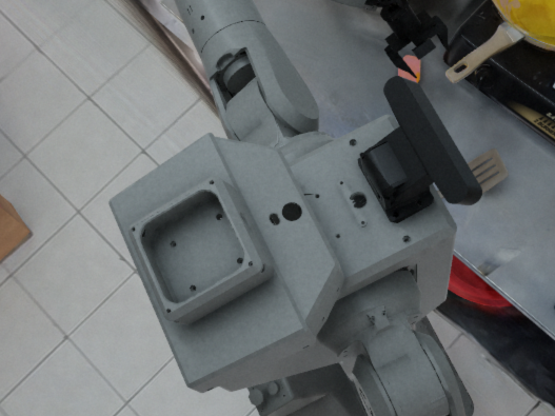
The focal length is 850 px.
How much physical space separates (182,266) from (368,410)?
1.094 ft

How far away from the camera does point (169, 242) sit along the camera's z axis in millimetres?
1019

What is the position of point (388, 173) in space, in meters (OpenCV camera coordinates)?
(0.131, -0.041, 1.007)

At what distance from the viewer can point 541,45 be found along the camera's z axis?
5.621 feet

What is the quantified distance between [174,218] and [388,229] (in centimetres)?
26.4

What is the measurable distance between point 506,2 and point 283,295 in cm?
111.3

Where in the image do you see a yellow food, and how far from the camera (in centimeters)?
(536, 7), 181.2 centimeters

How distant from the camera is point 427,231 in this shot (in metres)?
1.052

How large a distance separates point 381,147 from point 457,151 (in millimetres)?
90

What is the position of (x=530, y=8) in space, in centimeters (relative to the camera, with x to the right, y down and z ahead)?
(54.2, -42.7, 181.4)

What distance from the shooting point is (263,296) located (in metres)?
0.974

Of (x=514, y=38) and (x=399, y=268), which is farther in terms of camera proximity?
(x=514, y=38)

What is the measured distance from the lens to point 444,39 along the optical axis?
177.7 centimetres

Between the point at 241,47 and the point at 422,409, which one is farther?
the point at 241,47

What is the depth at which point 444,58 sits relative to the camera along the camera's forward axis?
1.926m

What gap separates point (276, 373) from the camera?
1.332 metres

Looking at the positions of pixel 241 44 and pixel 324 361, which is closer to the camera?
pixel 241 44

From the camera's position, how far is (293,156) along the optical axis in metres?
1.161
